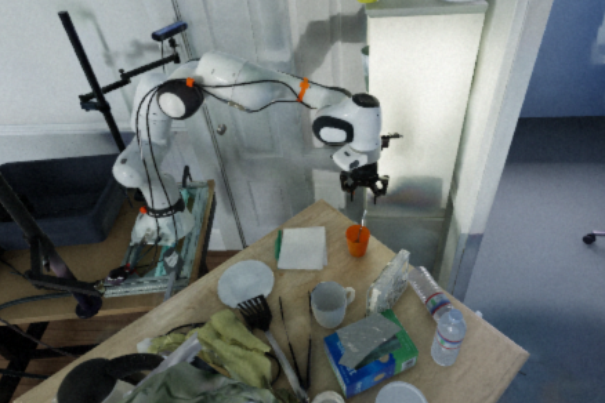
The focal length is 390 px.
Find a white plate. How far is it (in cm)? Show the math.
Location: (253, 275)
Opposite edges: (220, 299), (270, 267)
Size in pixels = sqrt((270 - 220)^2 + (299 - 267)^2) = 59 px
Actual size ≈ 17.3 cm
Distance from the camera = focal length * actual size / size in pixels = 390 * 17.3 / 59 = 114.4 cm
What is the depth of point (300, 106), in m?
1.829
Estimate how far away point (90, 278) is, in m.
1.338
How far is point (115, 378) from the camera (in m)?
0.810
